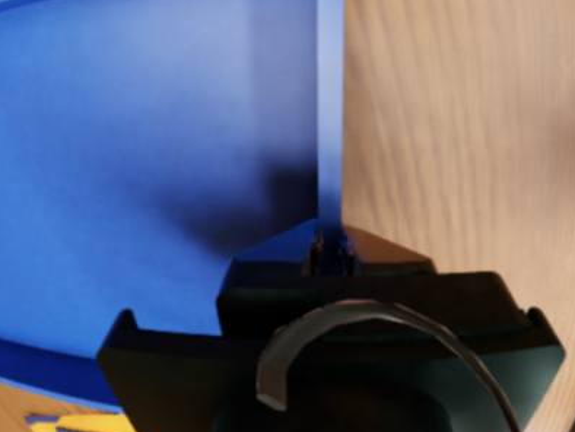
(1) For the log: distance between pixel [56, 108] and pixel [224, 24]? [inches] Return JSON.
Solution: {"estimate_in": 3.6}
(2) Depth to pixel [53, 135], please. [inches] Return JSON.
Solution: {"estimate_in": 6.9}
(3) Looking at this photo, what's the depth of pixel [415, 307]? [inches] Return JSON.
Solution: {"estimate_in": 3.3}
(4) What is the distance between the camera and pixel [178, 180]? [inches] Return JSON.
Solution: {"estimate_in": 7.1}
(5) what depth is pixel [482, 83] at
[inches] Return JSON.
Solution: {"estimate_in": 7.0}
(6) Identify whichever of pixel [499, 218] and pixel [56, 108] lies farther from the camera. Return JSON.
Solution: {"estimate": "pixel [499, 218]"}
